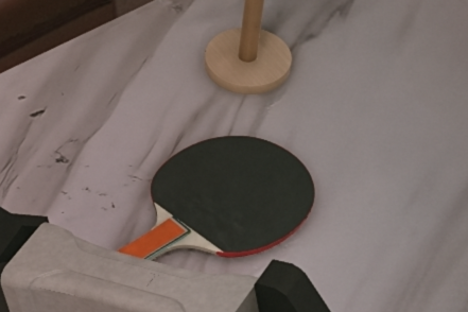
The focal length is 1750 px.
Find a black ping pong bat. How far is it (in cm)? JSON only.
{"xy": [260, 177], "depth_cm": 172.7}
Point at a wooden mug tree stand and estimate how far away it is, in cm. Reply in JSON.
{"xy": [232, 55], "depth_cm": 183.2}
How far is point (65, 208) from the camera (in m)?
1.717
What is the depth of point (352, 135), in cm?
177.3
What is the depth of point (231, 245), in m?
1.668
